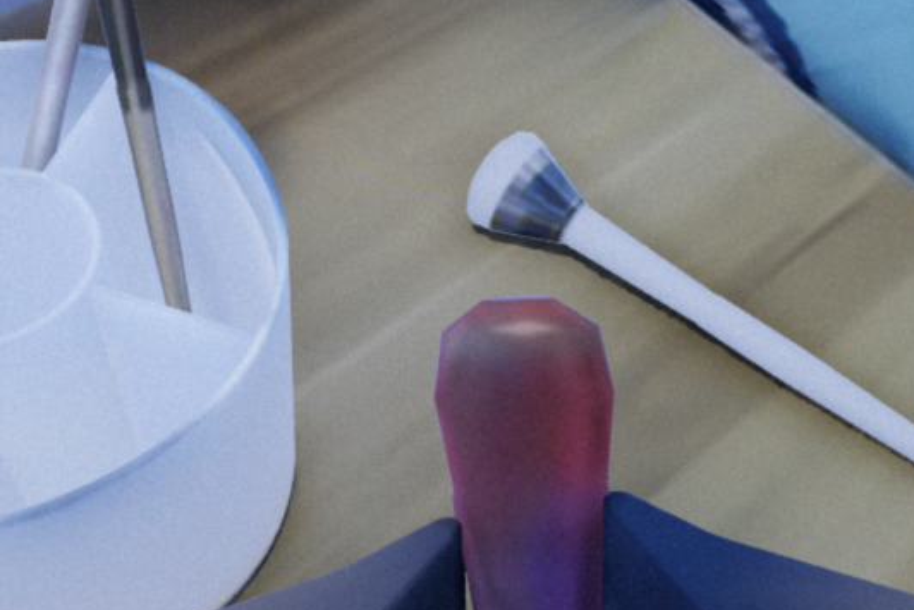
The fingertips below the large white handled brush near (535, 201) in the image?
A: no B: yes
B

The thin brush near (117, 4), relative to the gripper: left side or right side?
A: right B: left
B

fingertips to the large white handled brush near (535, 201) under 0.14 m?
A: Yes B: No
B

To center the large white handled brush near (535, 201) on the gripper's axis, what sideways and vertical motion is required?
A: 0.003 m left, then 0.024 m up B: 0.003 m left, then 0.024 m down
B

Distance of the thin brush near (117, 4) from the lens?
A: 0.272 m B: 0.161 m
A

